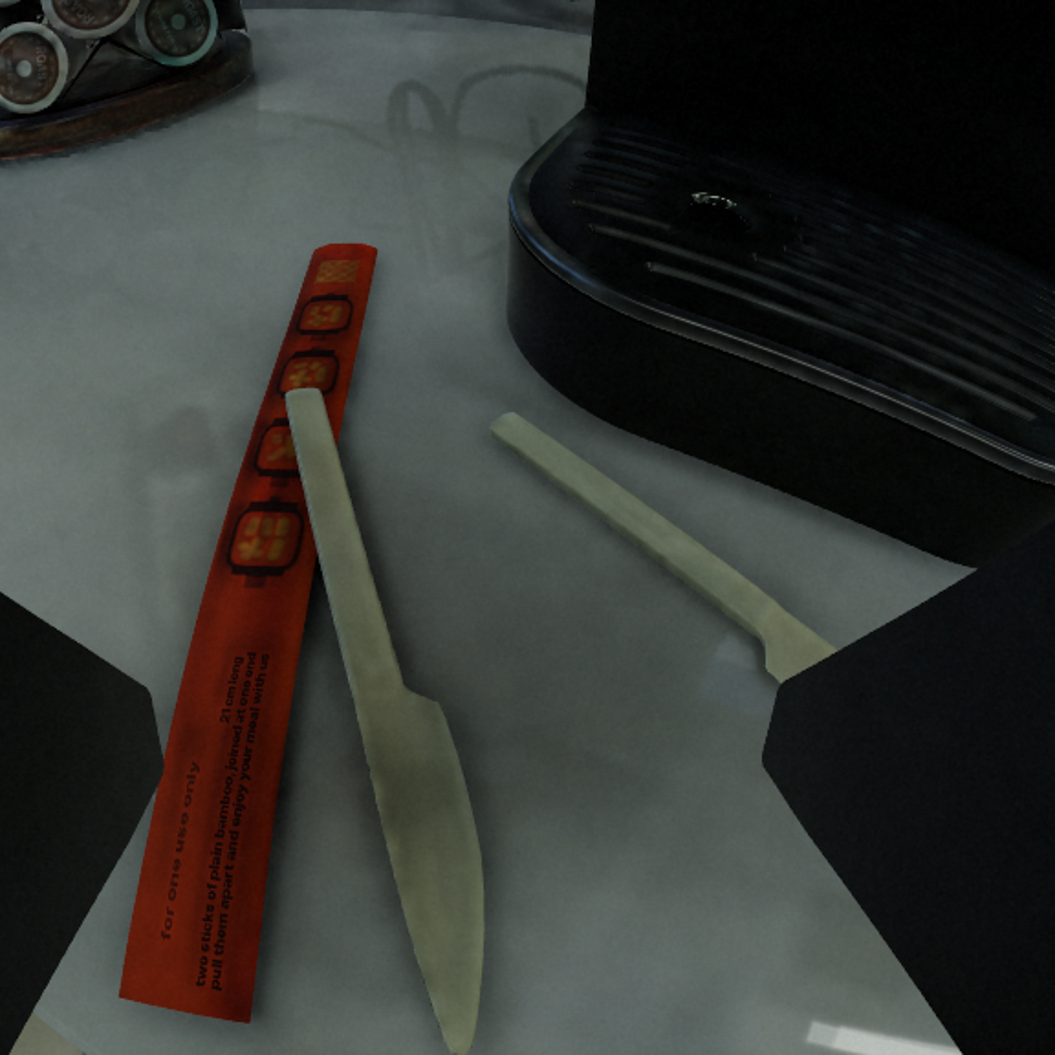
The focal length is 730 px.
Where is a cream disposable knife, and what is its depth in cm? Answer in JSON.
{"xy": [453, 907], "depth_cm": 11.1}
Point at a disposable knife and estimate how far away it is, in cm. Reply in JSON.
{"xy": [698, 568], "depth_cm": 15.1}
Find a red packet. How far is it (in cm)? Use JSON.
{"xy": [215, 900], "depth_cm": 10.9}
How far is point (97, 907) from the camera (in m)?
0.111
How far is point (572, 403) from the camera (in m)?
0.189
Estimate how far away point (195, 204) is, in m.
0.268
